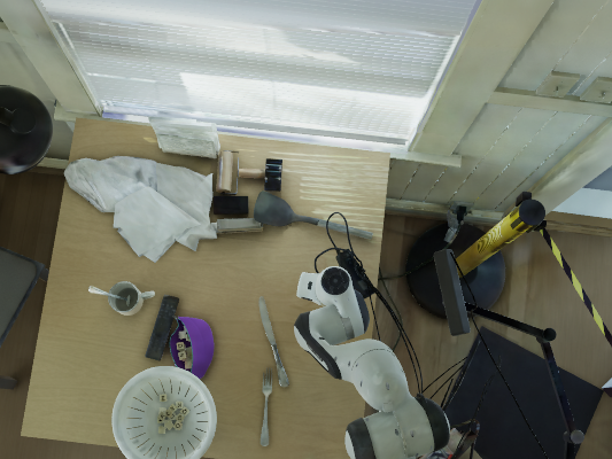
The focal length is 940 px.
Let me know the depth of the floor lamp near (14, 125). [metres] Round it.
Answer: 2.0
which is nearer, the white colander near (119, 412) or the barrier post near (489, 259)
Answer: white colander
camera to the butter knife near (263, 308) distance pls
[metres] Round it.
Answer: 2.6
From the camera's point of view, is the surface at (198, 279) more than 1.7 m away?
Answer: Yes
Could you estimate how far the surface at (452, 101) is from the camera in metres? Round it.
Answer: 2.3
